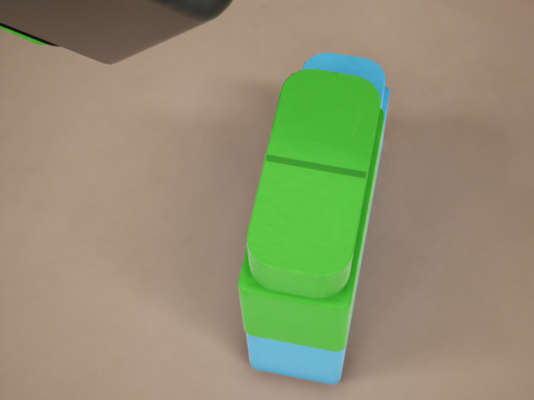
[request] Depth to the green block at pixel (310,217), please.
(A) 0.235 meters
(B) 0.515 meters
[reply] (A)
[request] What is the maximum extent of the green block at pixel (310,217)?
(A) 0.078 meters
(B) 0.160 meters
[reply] (A)
